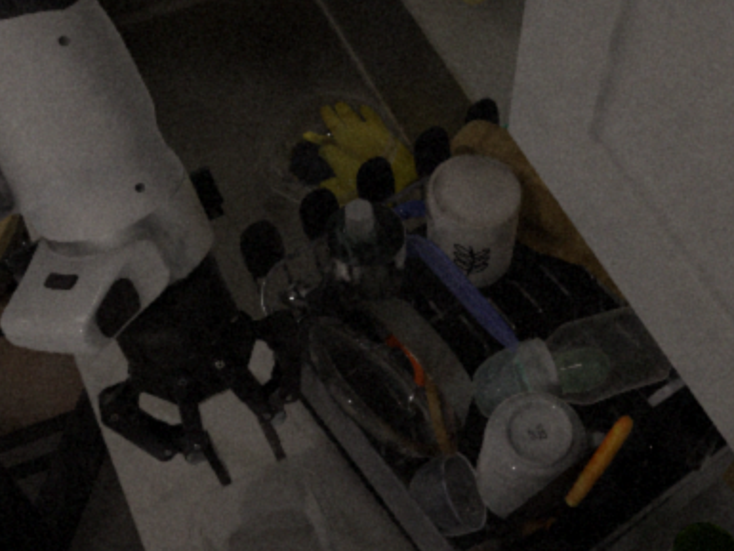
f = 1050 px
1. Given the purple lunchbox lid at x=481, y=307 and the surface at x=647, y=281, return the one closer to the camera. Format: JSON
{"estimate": "surface at x=647, y=281"}
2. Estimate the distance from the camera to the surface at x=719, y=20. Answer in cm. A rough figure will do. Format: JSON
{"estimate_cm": 41}
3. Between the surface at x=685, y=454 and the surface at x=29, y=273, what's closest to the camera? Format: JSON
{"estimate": "surface at x=29, y=273"}
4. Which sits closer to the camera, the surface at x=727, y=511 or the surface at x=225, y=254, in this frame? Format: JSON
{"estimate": "surface at x=727, y=511"}
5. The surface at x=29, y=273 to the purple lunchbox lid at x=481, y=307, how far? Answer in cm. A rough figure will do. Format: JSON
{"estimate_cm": 33}
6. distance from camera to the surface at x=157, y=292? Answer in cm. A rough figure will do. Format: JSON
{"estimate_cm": 60}
